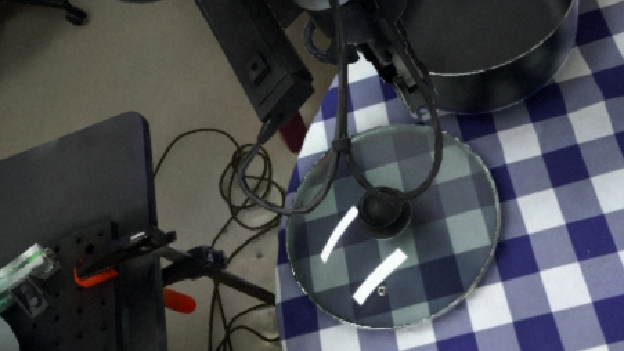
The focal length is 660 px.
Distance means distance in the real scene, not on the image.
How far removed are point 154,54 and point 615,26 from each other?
1.61m

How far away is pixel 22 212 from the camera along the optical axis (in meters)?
0.78

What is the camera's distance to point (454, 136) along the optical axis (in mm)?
759

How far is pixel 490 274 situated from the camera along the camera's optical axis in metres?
0.67

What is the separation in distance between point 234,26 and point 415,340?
383 mm

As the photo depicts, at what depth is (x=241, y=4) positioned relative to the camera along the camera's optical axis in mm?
451

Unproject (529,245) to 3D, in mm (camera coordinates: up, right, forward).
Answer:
(-73, 228, 671)

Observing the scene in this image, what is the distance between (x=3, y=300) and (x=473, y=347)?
0.48 m

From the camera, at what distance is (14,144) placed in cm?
214.4

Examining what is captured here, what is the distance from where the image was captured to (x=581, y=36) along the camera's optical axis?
2.474 feet

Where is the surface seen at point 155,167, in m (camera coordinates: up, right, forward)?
(0.021, -0.428, 1.902)

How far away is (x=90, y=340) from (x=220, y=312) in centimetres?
97.3

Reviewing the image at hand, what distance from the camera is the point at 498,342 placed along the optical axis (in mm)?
641

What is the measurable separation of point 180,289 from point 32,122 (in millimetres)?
833

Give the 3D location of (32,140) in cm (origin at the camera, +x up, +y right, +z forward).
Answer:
(10.6, -83.9, 212.4)

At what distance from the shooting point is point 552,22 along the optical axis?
30.41 inches

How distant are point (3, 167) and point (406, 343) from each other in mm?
511

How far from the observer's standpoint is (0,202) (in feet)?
2.62
